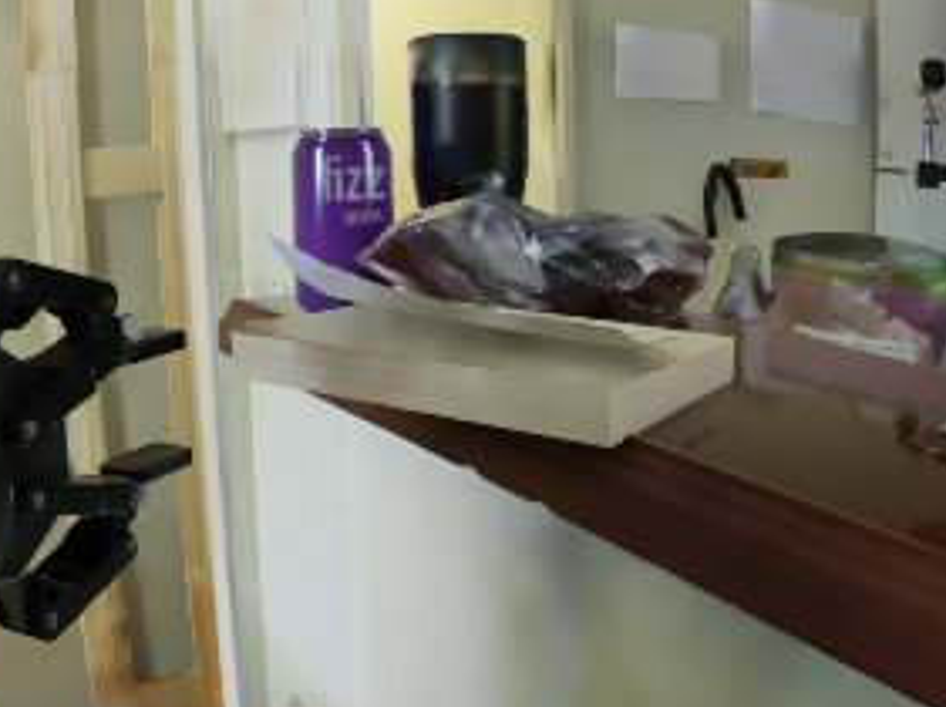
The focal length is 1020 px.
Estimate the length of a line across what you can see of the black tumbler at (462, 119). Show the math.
Real span: about 8.4 cm
Edge pixels: (407, 119), (527, 119)
Span in pixels = 527 - 407 = 120 px
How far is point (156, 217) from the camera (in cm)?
172.6
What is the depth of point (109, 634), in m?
1.88
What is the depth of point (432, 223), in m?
0.53
